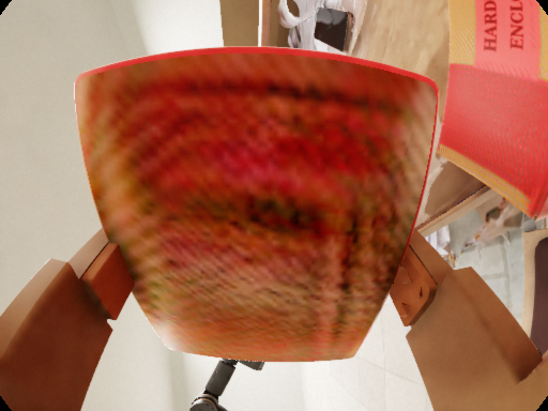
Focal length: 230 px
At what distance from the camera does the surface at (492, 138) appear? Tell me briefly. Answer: About 7.0 cm from the camera.
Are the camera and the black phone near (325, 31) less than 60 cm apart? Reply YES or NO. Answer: YES
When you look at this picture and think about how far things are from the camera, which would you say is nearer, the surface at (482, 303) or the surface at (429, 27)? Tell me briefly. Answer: the surface at (482, 303)
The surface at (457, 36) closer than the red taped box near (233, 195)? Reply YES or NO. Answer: NO
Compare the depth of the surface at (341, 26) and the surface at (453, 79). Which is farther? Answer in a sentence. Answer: The surface at (341, 26) lies farther out.
